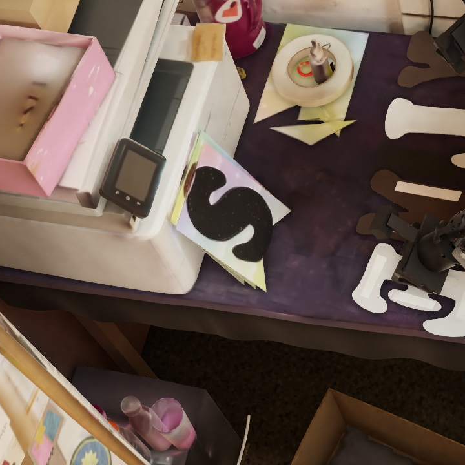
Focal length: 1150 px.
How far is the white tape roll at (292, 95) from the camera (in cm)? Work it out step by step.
Real size: about 13.8 cm
Edges: (273, 81), (351, 59)
Size in the image = sqrt((351 - 273)^2 + (81 - 59)^2) = 81 px
Distance = focal length * real size / size in the image = 1150 * 13.8 / 81 = 195.9 cm
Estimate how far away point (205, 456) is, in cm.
236.7
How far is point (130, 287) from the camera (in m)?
1.84
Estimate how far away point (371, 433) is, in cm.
247.0
